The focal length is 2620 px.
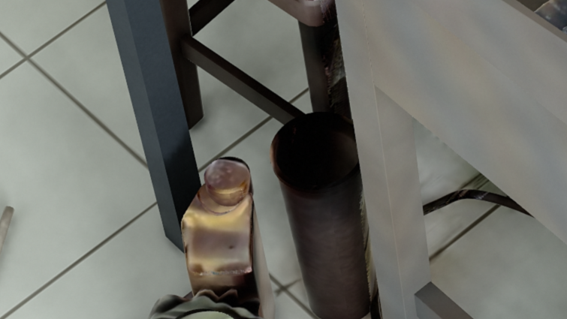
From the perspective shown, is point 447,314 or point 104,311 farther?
point 104,311

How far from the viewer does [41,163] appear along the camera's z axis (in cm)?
331.9

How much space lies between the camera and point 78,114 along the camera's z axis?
3360 mm

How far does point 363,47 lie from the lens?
8.312 feet

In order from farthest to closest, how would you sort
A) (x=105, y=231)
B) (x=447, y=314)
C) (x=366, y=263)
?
1. (x=105, y=231)
2. (x=366, y=263)
3. (x=447, y=314)

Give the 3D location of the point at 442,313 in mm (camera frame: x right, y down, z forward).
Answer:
(174, 168, 2859)

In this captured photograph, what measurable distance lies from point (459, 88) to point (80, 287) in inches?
35.96

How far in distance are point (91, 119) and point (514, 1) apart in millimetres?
1218

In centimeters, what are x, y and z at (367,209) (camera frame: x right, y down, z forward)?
(9.0, 5.4, 279.0)

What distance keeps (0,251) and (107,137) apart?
21.5 centimetres

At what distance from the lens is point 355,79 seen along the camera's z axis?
8.521ft

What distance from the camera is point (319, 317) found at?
122.91 inches

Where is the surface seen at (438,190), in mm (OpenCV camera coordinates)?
(190, 38, 3223)

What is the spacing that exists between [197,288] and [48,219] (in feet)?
1.19

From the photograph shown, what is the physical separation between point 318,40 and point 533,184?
1.793ft

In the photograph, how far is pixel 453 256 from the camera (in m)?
3.16

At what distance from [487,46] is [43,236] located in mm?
1075

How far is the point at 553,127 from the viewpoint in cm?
230.0

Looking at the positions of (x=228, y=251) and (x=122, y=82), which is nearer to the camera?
(x=228, y=251)

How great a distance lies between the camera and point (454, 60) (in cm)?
238.1

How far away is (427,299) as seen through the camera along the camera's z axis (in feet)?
9.42

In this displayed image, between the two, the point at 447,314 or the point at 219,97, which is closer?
the point at 447,314

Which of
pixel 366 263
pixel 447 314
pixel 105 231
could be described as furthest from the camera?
pixel 105 231
